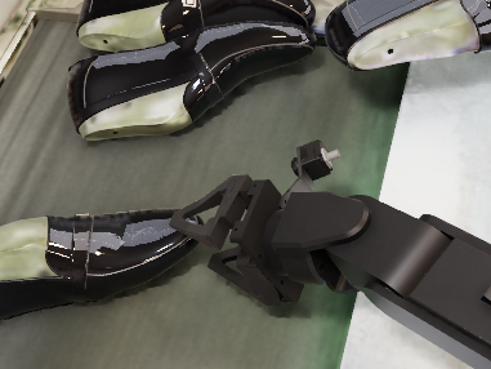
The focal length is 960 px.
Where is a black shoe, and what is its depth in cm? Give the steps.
Pixel: (120, 247)
Edge pixels: (50, 215), (69, 304)
Apparent size = sqrt((69 - 50)^2 + (304 - 215)^2) = 91 px
Actual size ≈ 8.9 cm
Depth = focal length * actual size / apparent size = 960 * 8.9 / 91 = 93.9 cm
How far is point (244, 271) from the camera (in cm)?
82.2
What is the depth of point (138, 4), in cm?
105.9
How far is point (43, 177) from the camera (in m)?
1.029
